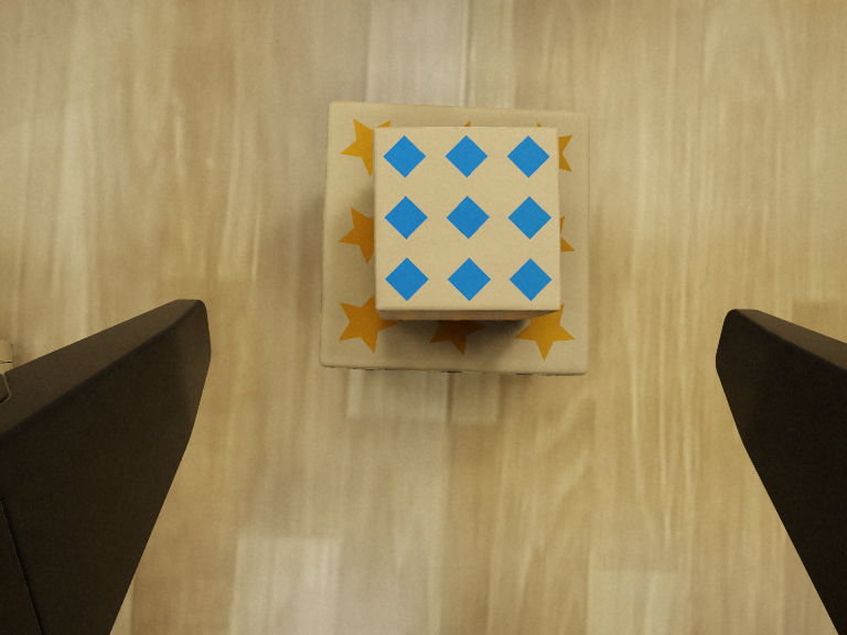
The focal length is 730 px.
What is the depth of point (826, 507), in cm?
8.9
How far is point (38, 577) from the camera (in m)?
0.071
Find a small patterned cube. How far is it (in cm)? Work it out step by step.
Pixel: (430, 200)
Edges: (467, 127), (467, 319)
Apparent span = 319 − 127 = 192 px
Actual span ≈ 3.1 cm
Distance from the camera = focal length × actual span ÷ apparent span = 730 × 3.1 ÷ 192 = 11.8 cm
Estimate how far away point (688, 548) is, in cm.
19.8
